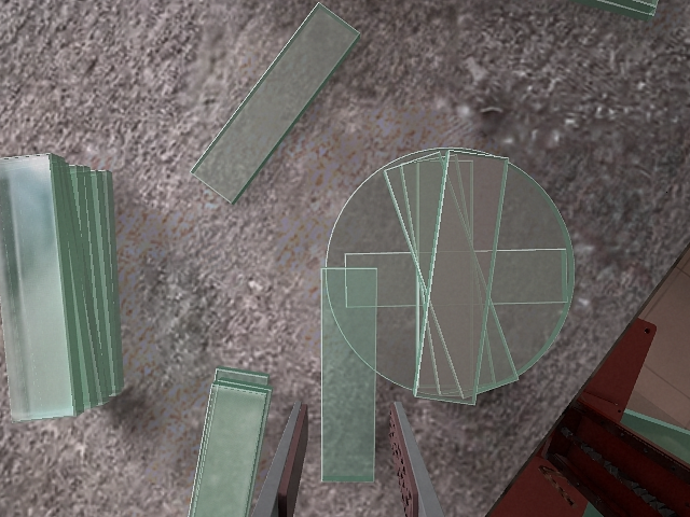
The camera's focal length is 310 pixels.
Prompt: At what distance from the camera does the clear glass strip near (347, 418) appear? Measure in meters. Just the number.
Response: 0.168

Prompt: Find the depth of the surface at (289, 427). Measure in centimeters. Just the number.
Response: 13.7

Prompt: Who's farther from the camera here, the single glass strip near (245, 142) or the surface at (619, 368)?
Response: surface at (619, 368)

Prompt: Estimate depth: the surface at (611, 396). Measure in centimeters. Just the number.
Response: 67.9

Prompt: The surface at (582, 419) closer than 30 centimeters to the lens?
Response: no

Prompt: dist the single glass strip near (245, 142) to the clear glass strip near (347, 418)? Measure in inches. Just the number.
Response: 6.4

